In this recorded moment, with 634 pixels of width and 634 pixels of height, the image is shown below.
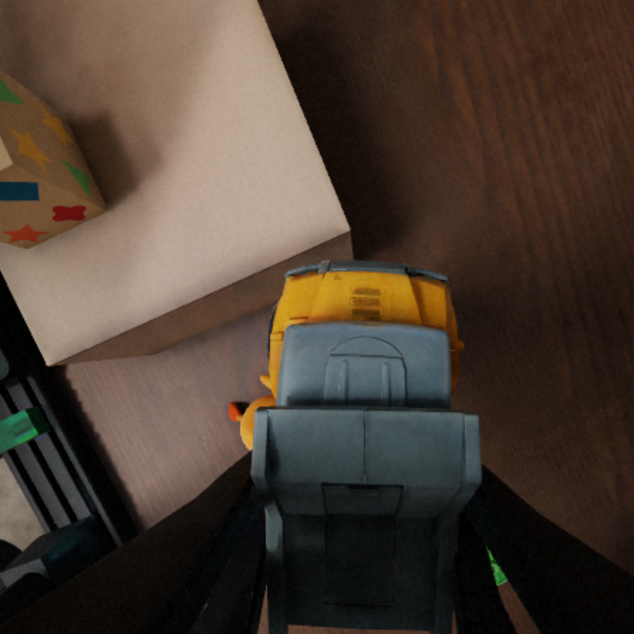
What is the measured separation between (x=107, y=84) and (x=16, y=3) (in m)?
0.058

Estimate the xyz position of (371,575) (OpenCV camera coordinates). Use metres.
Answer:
(0.014, 0.065, 0.073)

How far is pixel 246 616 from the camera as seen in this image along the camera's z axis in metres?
0.063

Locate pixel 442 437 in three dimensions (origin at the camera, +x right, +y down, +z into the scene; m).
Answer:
(0.024, 0.024, 0.060)

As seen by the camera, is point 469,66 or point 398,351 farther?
point 469,66

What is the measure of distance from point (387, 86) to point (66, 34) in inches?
7.88

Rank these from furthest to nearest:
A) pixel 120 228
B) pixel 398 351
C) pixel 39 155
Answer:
pixel 120 228, pixel 39 155, pixel 398 351

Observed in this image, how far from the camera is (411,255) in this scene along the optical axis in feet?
0.898

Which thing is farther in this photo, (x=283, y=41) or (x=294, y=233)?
(x=283, y=41)

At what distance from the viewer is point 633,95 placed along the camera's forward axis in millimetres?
264

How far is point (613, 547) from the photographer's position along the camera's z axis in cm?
23.7

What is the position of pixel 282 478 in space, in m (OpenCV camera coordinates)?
(-0.007, 0.033, 0.063)

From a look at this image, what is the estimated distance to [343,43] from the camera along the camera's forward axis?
29.1 centimetres

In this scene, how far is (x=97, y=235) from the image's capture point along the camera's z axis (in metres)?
0.193

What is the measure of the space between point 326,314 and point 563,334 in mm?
255

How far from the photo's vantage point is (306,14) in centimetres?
29.6

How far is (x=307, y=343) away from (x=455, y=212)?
24.2 cm

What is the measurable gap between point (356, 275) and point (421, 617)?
0.298ft

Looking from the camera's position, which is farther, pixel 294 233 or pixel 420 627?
pixel 294 233

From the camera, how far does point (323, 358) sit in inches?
2.87

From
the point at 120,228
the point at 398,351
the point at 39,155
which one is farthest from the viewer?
the point at 120,228

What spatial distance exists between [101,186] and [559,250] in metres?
0.307

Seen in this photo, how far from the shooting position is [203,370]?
0.942 ft
